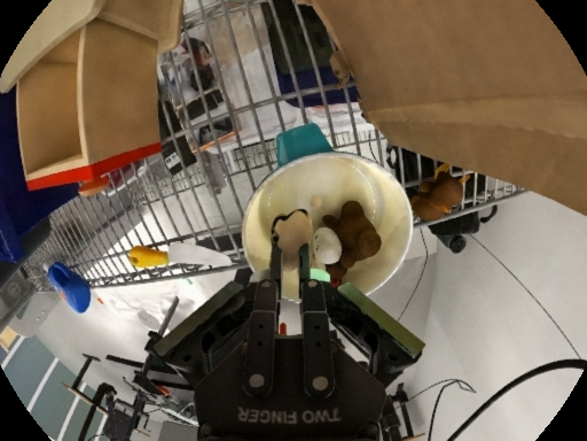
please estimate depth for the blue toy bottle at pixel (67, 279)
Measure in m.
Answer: 0.24 m
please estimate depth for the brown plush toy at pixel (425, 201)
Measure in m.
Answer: 0.18 m
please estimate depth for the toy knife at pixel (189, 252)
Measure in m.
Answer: 0.23 m
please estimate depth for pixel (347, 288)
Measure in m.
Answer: 0.12 m
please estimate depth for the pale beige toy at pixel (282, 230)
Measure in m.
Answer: 0.16 m
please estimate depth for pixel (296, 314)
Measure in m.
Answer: 1.30 m
